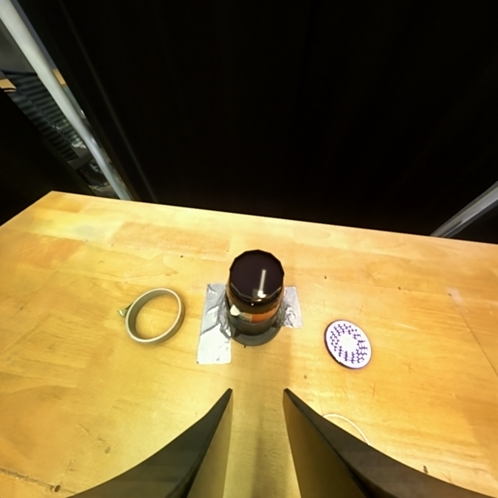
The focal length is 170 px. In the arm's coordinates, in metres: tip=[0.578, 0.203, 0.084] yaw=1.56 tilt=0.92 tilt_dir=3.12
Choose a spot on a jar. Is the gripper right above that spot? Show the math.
Jar: pixel (257, 296)
Going straight down, the gripper lands at: (251, 385)
Error right in the picture ≈ 0.005 m
Error up in the picture ≈ 0.072 m
Picture right, in the arm's axes = (cos(yaw), sin(yaw)) = (cos(1.56), sin(1.56)) = (0.011, 1.000)
Picture up, in the arm's axes = (-sin(yaw), cos(yaw)) = (-1.000, 0.011)
Move = error right × picture right + error up × picture up = 0.005 × (0.011, 1.000) + 0.072 × (-1.000, 0.011) = (-0.072, 0.006) m
New position = tip + move = (0.578, 0.203) + (-0.072, 0.006) = (0.506, 0.209) m
Length of the move = √((-0.072)² + 0.006²) = 0.072 m
Lined up (within 0.02 m)? 0.072 ≥ 0.02, so no
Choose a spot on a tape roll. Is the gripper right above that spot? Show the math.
Tape roll: pixel (145, 297)
Going straight down, the gripper lands at: (251, 385)
Error right in the picture ≈ -0.176 m
Error up in the picture ≈ 0.118 m
Picture right, in the arm's axes = (cos(yaw), sin(yaw)) = (cos(1.56), sin(1.56)) = (0.011, 1.000)
Picture up, in the arm's axes = (-sin(yaw), cos(yaw)) = (-1.000, 0.011)
Move = error right × picture right + error up × picture up = -0.176 × (0.011, 1.000) + 0.118 × (-1.000, 0.011) = (-0.120, -0.175) m
New position = tip + move = (0.578, 0.203) + (-0.120, -0.175) = (0.458, 0.028) m
Length of the move = √((-0.120)² + (-0.175)²) = 0.212 m
Lined up (within 0.02 m)? 0.212 ≥ 0.02, so no
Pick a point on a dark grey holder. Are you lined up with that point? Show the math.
Dark grey holder: pixel (244, 331)
Going straight down, the gripper lands at: (251, 385)
Error right in the picture ≈ -0.010 m
Error up in the picture ≈ 0.063 m
Picture right, in the arm's axes = (cos(yaw), sin(yaw)) = (cos(1.56), sin(1.56)) = (0.011, 1.000)
Picture up, in the arm's axes = (-sin(yaw), cos(yaw)) = (-1.000, 0.011)
Move = error right × picture right + error up × picture up = -0.010 × (0.011, 1.000) + 0.063 × (-1.000, 0.011) = (-0.063, -0.009) m
New position = tip + move = (0.578, 0.203) + (-0.063, -0.009) = (0.515, 0.194) m
Length of the move = √((-0.063)² + (-0.009)²) = 0.064 m
Lined up (within 0.02 m)? 0.064 ≥ 0.02, so no
